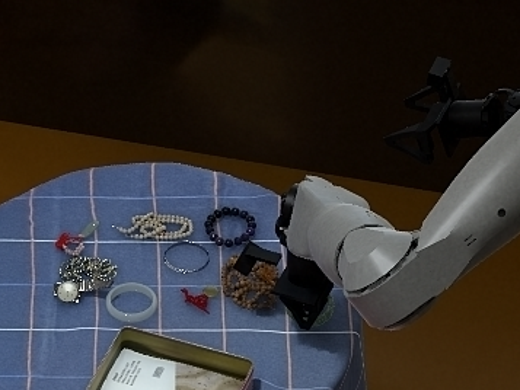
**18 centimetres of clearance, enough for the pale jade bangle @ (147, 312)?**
Yep.

